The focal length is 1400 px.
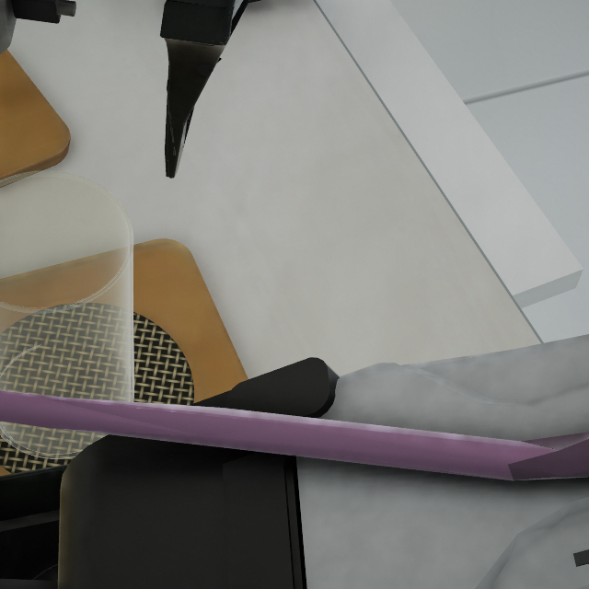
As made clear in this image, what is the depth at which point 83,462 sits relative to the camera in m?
0.267

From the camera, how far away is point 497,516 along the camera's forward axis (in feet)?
0.711

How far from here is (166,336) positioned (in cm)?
65.8

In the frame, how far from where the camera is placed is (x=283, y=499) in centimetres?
23.6

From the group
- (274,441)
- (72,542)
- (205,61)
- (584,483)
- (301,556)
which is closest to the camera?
(584,483)

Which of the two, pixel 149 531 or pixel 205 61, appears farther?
pixel 205 61

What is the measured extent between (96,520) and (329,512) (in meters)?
0.049

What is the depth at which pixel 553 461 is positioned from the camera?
0.688ft

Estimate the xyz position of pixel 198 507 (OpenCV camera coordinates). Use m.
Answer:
(-0.017, 0.037, 0.245)

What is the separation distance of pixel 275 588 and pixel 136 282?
456 millimetres

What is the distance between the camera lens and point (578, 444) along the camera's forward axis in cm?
20.8

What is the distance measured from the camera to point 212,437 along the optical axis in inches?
9.47

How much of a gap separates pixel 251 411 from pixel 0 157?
1.649 feet

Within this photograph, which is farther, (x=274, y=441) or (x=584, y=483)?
(x=274, y=441)

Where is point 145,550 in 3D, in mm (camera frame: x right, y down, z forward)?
(-26, 45, 246)

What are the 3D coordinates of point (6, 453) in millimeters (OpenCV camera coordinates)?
(-127, 70, 615)

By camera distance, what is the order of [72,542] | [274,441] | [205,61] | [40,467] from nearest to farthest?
[274,441] < [72,542] < [205,61] < [40,467]

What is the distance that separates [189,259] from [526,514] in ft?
1.582

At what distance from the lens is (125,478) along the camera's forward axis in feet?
0.843

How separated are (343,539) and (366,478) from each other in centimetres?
1.1

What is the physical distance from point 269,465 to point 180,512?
1.9cm

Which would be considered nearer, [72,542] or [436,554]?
[436,554]

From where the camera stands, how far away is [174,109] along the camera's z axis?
494mm
